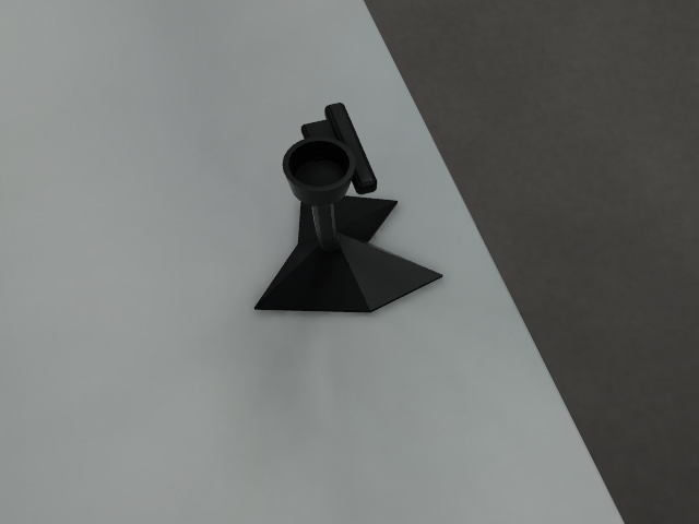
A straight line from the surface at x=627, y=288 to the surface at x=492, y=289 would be 97.8 centimetres long.
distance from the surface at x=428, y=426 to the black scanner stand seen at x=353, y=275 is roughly 14.8 centimetres
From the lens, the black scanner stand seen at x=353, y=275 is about 69.9 centimetres away.
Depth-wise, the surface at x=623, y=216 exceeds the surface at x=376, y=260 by 98.3 centimetres.
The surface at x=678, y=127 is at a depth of 184.2 centimetres.
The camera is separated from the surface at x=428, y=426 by 63.4 centimetres.
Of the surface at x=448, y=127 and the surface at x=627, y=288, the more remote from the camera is the surface at x=448, y=127.
